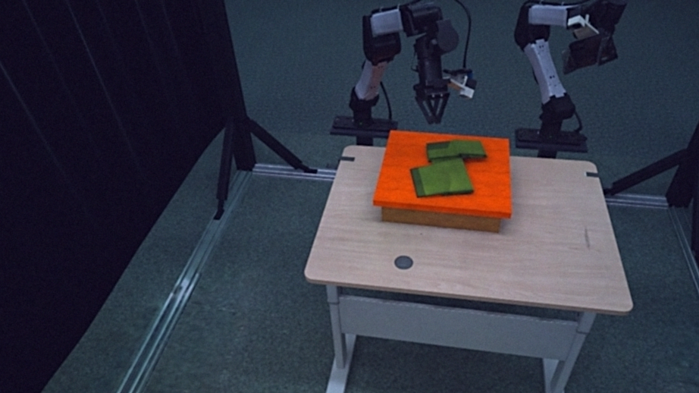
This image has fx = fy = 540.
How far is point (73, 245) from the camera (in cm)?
196.6
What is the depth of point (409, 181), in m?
1.47
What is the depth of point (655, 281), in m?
2.15
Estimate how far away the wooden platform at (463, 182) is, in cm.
148.4
